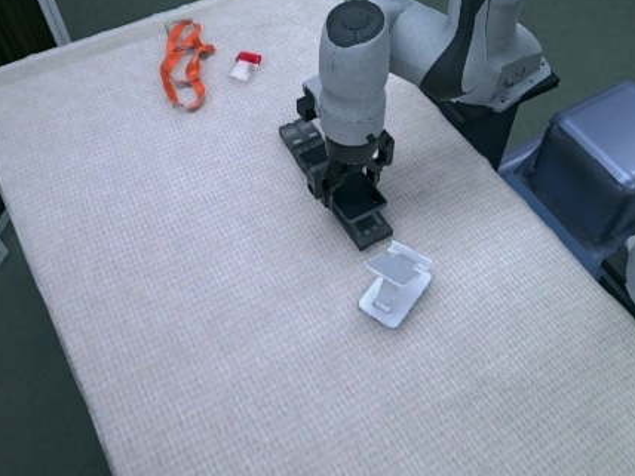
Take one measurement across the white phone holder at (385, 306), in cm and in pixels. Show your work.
Real span: about 11.3 cm
Edge pixels: (368, 315), (412, 250)
Span in the image = sqrt((412 - 368)^2 + (315 - 250)^2) = 78 px
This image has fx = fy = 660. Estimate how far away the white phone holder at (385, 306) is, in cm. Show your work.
Depth = focal length * real span / span in the image = 660 * 11.3 / 78 = 95.6 cm
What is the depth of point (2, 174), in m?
1.094
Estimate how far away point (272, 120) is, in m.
1.177
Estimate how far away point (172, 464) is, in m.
0.825
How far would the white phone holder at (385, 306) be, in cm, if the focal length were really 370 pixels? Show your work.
Depth = focal length * real span / span in the image = 370 * 11.3 / 78 = 53.6 cm
